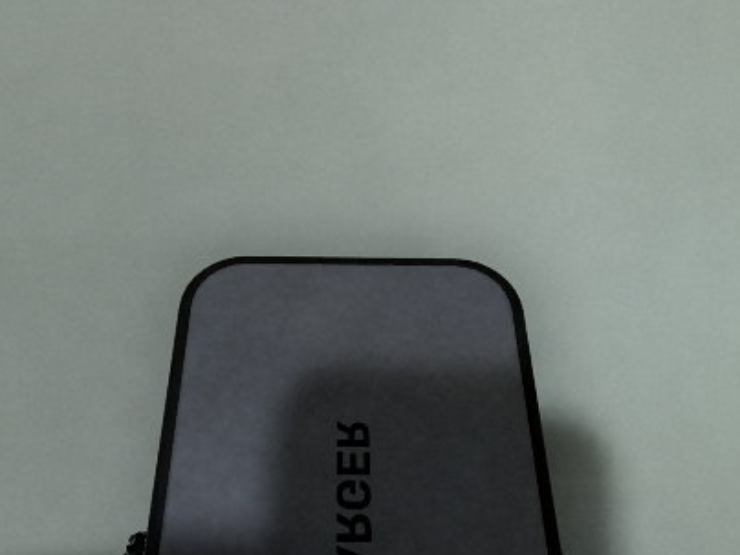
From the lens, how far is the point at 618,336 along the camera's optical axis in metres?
0.128

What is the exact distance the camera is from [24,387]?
130mm

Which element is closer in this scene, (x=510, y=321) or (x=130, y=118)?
(x=510, y=321)

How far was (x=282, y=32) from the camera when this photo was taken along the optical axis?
5.30 inches

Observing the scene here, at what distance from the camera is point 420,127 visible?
0.434ft

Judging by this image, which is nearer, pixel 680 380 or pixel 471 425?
pixel 471 425

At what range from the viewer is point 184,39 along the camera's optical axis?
0.135 meters

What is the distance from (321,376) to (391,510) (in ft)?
0.053

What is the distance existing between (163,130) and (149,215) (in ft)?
0.046

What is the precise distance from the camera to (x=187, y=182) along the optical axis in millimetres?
132

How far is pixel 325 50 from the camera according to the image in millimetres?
134

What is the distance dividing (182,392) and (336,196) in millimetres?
51

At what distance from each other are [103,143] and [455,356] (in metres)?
0.073

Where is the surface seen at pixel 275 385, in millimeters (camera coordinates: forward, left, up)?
(90, 10, -12)

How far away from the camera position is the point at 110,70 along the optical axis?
13.5 cm

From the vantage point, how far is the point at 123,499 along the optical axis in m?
0.127

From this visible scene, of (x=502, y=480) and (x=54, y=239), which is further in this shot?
(x=54, y=239)

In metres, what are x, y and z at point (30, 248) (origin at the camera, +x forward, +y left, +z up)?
(0.132, 0.055, 0.005)

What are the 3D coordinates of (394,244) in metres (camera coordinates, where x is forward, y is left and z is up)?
(0.130, -0.004, 0.005)

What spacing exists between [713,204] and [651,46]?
26 mm

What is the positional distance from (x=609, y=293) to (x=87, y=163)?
0.277 ft
